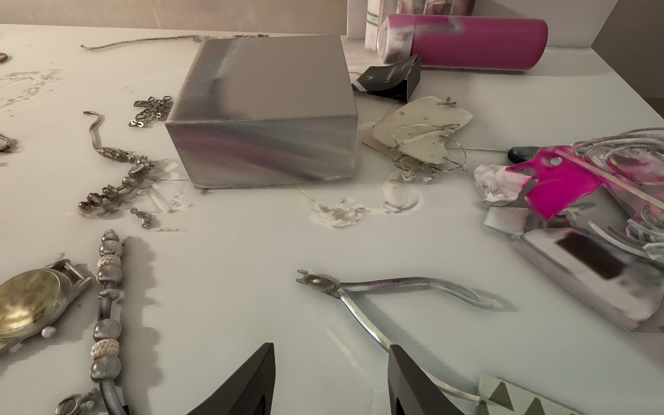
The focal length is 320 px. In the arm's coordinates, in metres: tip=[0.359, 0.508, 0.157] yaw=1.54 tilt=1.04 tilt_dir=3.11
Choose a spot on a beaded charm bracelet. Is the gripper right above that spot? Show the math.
Beaded charm bracelet: pixel (104, 349)
Spot straight below the gripper: (332, 393)
Gap right in the picture: about -0.109 m
Gap up in the picture: about 0.015 m
Picture right, in the arm's axes = (cos(yaw), sin(yaw)) = (cos(1.54), sin(1.54)) = (0.031, 1.000)
Picture up, in the arm's axes = (-sin(yaw), cos(yaw)) = (-1.000, 0.031)
Move = gap right * picture right + gap up * picture up = -0.109 * (0.031, 1.000) + 0.015 * (-1.000, 0.031) = (-0.018, -0.109) m
New position = tip + move = (0.359, 0.508) + (-0.018, -0.109) = (0.341, 0.399) m
Length of the move = sqrt((-0.018)^2 + (-0.109)^2) = 0.110 m
Lined up (within 0.02 m)? 0.110 >= 0.02, so no
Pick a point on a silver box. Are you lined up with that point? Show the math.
Silver box: pixel (244, 111)
Spot straight below the gripper: (332, 393)
Gap right in the picture: about -0.057 m
Gap up in the picture: about 0.143 m
Picture right, in the arm's axes = (cos(yaw), sin(yaw)) = (cos(1.54), sin(1.54)) = (0.031, 1.000)
Picture up, in the arm's axes = (-sin(yaw), cos(yaw)) = (-1.000, 0.031)
Move = gap right * picture right + gap up * picture up = -0.057 * (0.031, 1.000) + 0.143 * (-1.000, 0.031) = (-0.145, -0.053) m
New position = tip + move = (0.359, 0.508) + (-0.145, -0.053) = (0.214, 0.455) m
Length of the move = sqrt((-0.145)^2 + (-0.053)^2) = 0.154 m
Lined up (within 0.02 m)? 0.154 >= 0.02, so no
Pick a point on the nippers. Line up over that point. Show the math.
Nippers: pixel (325, 287)
Spot straight below the gripper: (332, 393)
Gap right in the picture: about -0.005 m
Gap up in the picture: about 0.050 m
Picture right, in the arm's axes = (cos(yaw), sin(yaw)) = (cos(1.54), sin(1.54)) = (0.031, 1.000)
Picture up, in the arm's axes = (-sin(yaw), cos(yaw)) = (-1.000, 0.031)
Move = gap right * picture right + gap up * picture up = -0.005 * (0.031, 1.000) + 0.050 * (-1.000, 0.031) = (-0.050, -0.003) m
New position = tip + move = (0.359, 0.508) + (-0.050, -0.003) = (0.309, 0.505) m
Length of the move = sqrt((-0.050)^2 + (-0.003)^2) = 0.050 m
Lined up before moving (within 0.02 m)? 0.050 >= 0.02, so no
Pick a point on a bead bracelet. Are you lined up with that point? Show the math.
Bead bracelet: pixel (93, 200)
Spot straight below the gripper: (332, 393)
Gap right in the picture: about -0.163 m
Gap up in the picture: about 0.110 m
Picture right, in the arm's axes = (cos(yaw), sin(yaw)) = (cos(1.54), sin(1.54)) = (0.031, 1.000)
Picture up, in the arm's axes = (-sin(yaw), cos(yaw)) = (-1.000, 0.031)
Move = gap right * picture right + gap up * picture up = -0.163 * (0.031, 1.000) + 0.110 * (-1.000, 0.031) = (-0.115, -0.160) m
New position = tip + move = (0.359, 0.508) + (-0.115, -0.160) = (0.244, 0.348) m
Length of the move = sqrt((-0.115)^2 + (-0.160)^2) = 0.197 m
Lined up (within 0.02 m)? 0.197 >= 0.02, so no
